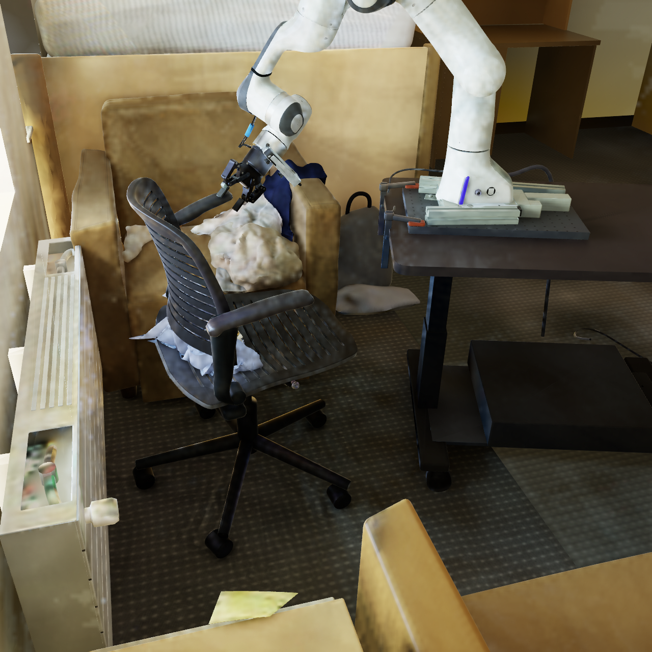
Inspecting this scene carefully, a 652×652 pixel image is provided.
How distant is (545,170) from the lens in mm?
2143

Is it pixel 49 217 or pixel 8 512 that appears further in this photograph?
pixel 49 217

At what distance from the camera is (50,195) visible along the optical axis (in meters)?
2.614

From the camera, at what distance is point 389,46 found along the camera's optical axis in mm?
2748

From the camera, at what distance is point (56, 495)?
1188 millimetres

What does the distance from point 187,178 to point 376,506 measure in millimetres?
1331

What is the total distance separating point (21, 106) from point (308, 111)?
1.146 metres

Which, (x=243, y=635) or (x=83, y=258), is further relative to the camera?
(x=83, y=258)

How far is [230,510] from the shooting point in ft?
6.041

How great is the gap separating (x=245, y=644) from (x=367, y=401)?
1.607m

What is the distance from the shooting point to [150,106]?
2.451 meters

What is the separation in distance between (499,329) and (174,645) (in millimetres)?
2230

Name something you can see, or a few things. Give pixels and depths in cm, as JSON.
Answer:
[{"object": "yellow sticky note", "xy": [269, 600], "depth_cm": 88.0}, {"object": "black chair", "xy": [208, 394], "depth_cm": 165.8}, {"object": "crumpled clothes", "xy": [258, 265], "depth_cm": 212.0}, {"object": "white cloth", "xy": [134, 234], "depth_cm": 239.6}]

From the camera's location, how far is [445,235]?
5.846 feet

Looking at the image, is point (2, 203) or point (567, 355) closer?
point (2, 203)

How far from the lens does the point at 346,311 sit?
9.512ft

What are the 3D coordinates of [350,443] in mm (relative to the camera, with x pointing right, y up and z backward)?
(77, -376, -2227)

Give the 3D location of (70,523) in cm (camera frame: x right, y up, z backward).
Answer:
(-40.7, -31.4, -111.1)
